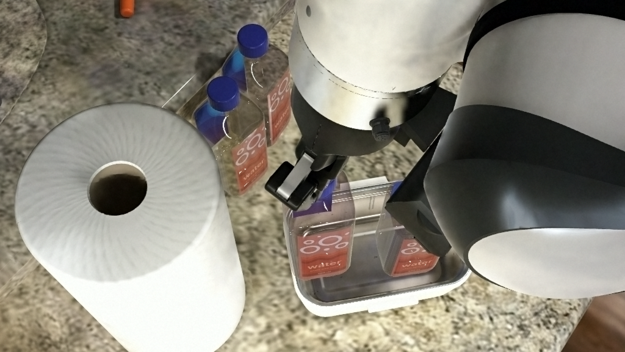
Input: Along the viewing direction, how far away is the white paper towel roll at pixel [93, 183]?
Output: about 535 mm
Input: How far from the camera would you say the spot at pixel [447, 67] is?
Output: about 361 mm
Input: Could you figure out which of the spot at pixel [476, 117] and the spot at pixel [215, 92] is farther away?
Output: the spot at pixel [215, 92]
Input: What's the z-distance of the spot at pixel [208, 178] from the camera?
Output: about 532 mm
Input: What distance separates the spot at pixel [494, 85] from the camera?
Output: about 278 mm
Input: how far is the spot at pixel [211, 307] from the white paper towel roll at pixel [93, 183] in real life
Output: about 167 mm
Input: depth check: the spot at pixel [71, 203] vs the spot at pixel [211, 307], which is farther
Output: the spot at pixel [211, 307]
